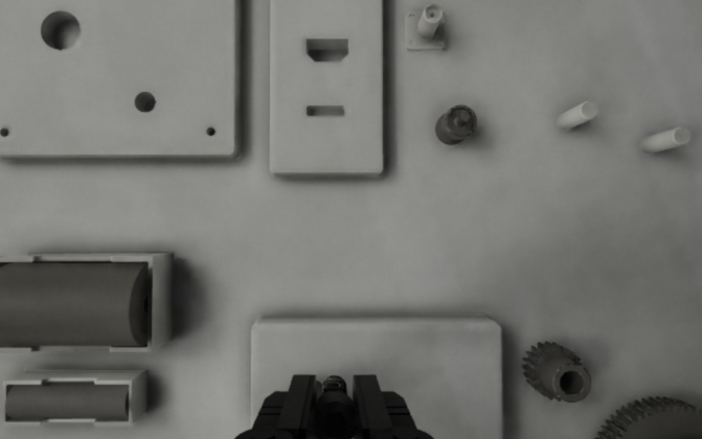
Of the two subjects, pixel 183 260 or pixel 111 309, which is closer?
pixel 111 309

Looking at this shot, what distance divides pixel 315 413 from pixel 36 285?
119mm

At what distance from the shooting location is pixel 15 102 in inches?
6.98

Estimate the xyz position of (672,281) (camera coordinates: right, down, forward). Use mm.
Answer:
(145, 28, 195)

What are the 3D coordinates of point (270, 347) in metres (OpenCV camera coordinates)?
(-0.034, 0.054, 0.174)

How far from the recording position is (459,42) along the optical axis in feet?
0.635

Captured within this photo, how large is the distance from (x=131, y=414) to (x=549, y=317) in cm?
18.6

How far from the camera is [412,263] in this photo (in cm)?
19.1

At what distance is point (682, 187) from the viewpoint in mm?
196

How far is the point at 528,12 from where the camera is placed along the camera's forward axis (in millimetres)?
195

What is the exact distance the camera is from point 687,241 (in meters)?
0.196

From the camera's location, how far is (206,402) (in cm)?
18.6

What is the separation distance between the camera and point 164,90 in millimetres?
180

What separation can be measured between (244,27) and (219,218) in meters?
0.089

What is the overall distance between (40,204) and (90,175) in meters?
0.026

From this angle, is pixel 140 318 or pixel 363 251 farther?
pixel 363 251

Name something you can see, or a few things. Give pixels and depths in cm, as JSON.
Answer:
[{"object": "thin grey rod", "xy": [113, 397], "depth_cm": 17.0}, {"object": "small dark bolt", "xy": [333, 419], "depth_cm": 12.1}, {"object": "small grey gear", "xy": [558, 376], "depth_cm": 17.1}, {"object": "small dark cylinder", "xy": [449, 126], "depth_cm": 17.9}, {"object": "thick grey cylinder", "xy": [84, 316], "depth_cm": 15.2}]
